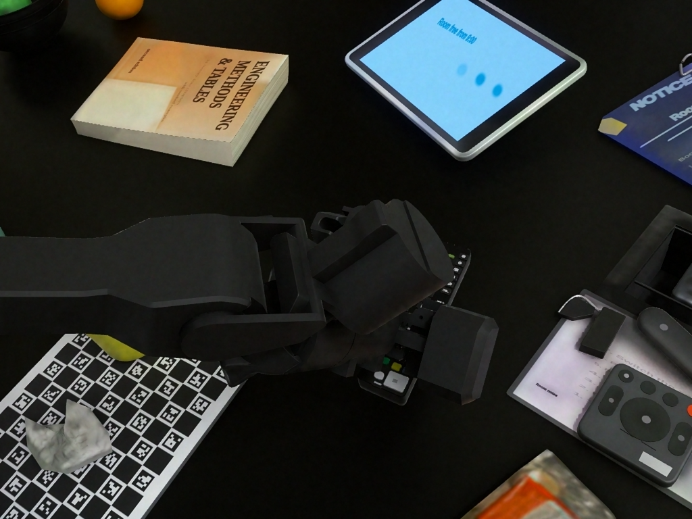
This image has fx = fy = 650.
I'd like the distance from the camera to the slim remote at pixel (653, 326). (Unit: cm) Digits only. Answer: 59.2
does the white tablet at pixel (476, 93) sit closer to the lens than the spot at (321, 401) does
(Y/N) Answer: N
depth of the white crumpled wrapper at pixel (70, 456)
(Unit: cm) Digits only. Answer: 57.9
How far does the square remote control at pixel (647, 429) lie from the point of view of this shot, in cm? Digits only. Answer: 53.5
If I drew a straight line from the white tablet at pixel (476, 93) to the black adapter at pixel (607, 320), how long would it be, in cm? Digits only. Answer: 32.1
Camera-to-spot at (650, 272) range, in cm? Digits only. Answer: 69.5
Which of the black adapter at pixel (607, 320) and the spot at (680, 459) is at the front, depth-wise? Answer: spot at (680, 459)
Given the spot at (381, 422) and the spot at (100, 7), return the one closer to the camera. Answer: spot at (381, 422)
